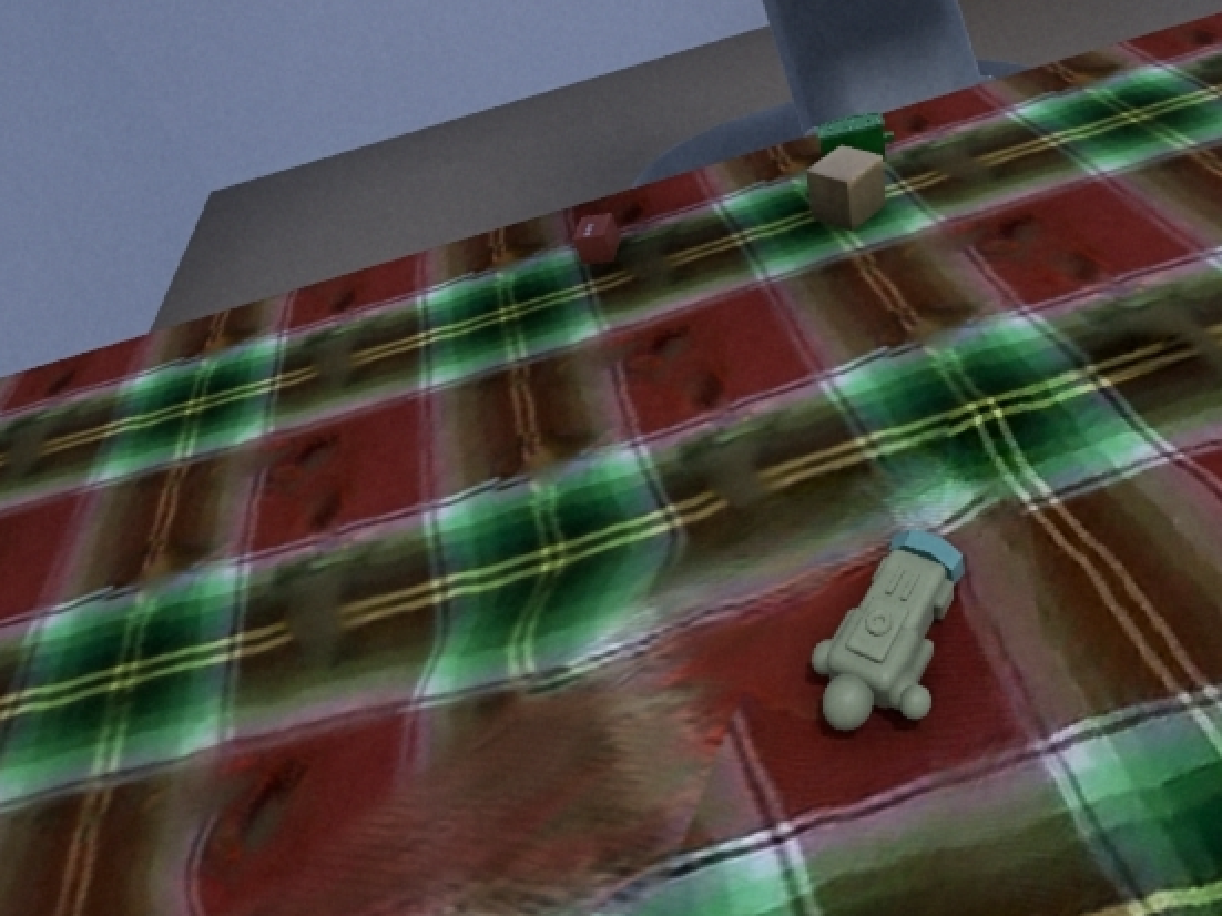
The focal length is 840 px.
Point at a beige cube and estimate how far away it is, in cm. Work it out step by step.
Location: (854, 174)
Opposite edges: (843, 146), (848, 230)
Apparent size = sqrt((848 - 843)^2 + (230 - 146)^2) = 84 px
True size ≈ 4.0 cm
Depth = focal length * true size / apparent size = 840 * 4.0 / 84 = 40.0 cm
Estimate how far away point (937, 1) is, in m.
0.78
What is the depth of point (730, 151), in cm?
103.2
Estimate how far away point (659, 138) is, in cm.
169.9
